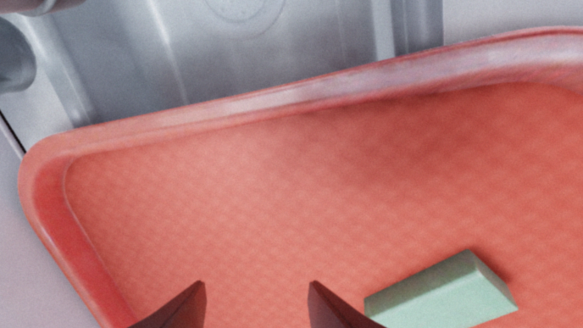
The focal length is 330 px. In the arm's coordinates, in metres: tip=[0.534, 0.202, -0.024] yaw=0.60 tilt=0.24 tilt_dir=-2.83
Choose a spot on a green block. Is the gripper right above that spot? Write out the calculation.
Green block: pixel (422, 303)
Spot straight below the gripper: (283, 194)
Gap right in the image ≈ 0.070 m
Gap up in the image ≈ -0.041 m
Image right, in the arm's axes = (cos(yaw), sin(yaw)) = (cos(0.60), sin(0.60)) = (0.825, 0.565)
Image up, in the arm's axes = (-sin(yaw), cos(yaw)) = (-0.565, 0.825)
Move = gap right · image right + gap up · image up = 0.070 · (0.825, 0.565) + (-0.041) · (-0.565, 0.825) = (0.081, 0.006) m
Target = tip + move = (0.534, 0.202) + (0.081, 0.006) = (0.615, 0.208) m
Distance to move = √(0.081² + 0.006²) = 0.081 m
Lined up (within 0.02 m)? 0.081 ≥ 0.02, so no
